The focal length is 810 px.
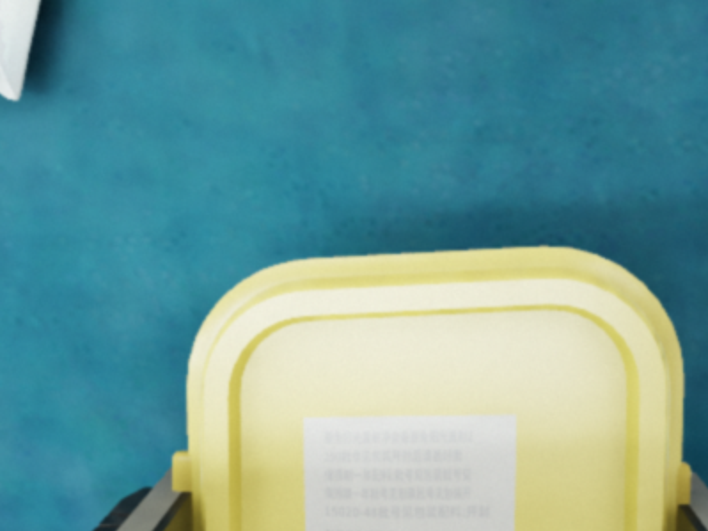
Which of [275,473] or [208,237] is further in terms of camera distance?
[208,237]

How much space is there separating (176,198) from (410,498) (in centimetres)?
8.8

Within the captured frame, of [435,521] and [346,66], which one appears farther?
[346,66]

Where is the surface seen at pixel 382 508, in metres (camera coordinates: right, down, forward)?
(0.004, 0.037, 0.124)

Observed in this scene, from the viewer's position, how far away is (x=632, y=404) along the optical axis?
4.62 inches

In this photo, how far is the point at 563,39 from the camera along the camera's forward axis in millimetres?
167

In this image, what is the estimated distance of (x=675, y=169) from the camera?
0.17 metres

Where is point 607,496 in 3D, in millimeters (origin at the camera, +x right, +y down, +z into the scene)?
(38, 35, 121)

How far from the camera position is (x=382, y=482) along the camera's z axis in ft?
0.41

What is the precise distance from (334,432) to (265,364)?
0.01m

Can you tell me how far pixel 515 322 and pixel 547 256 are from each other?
0.01 metres

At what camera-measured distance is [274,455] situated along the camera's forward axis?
125 millimetres

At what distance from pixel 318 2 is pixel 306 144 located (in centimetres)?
3.0

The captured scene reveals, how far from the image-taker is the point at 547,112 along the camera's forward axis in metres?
0.17

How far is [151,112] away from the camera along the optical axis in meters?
0.18

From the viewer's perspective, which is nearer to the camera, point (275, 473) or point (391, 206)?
point (275, 473)

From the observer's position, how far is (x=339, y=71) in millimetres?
172

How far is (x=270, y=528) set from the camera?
4.98 inches

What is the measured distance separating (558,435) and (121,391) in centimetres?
10.5

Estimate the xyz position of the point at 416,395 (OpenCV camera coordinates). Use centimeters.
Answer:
(0.9, 1.9, 12.2)

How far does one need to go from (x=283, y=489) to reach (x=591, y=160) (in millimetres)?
94
